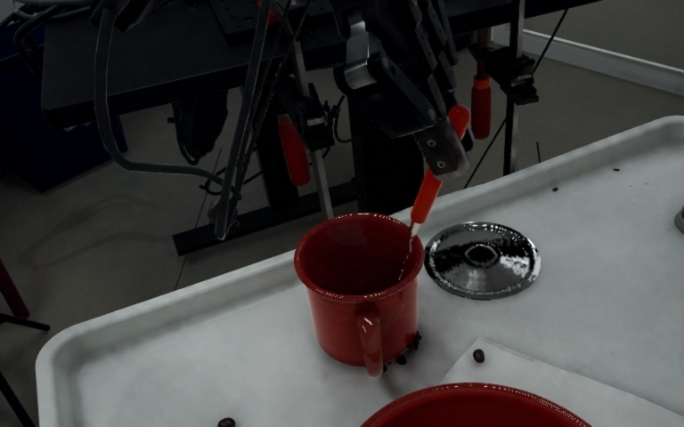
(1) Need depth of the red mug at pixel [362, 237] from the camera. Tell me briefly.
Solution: Maybe 19.3 inches.
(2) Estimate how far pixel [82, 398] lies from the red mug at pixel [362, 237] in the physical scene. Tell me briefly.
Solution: Best guess: 9.5 inches.
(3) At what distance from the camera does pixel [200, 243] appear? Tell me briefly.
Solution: About 65.4 inches from the camera.
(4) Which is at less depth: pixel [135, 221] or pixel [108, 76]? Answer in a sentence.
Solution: Pixel [108, 76] is closer to the camera.
